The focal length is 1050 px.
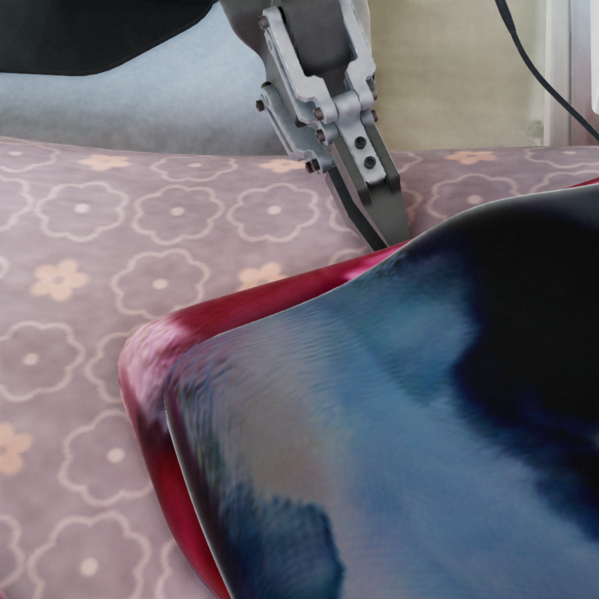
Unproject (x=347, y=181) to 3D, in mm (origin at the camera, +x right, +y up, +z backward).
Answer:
(21, 51, -454)

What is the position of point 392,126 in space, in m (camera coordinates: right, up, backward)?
(0.107, 0.200, -1.205)

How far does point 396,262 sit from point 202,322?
0.083m

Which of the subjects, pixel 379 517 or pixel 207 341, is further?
pixel 207 341

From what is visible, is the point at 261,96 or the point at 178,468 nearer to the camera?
the point at 178,468

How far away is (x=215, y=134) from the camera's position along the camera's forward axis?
85.8cm

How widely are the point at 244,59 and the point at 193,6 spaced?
0.073 meters

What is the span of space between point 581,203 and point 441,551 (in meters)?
0.130

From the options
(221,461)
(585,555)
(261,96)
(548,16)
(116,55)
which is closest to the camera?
(585,555)

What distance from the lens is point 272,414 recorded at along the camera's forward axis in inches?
13.40

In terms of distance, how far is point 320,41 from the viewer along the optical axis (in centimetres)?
44.9

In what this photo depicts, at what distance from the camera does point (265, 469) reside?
329 mm

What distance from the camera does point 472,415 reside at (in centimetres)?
33.6

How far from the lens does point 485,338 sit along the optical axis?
0.343 m

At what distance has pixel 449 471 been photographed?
1.079 feet

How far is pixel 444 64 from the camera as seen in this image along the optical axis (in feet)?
4.124

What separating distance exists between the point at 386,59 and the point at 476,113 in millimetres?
141
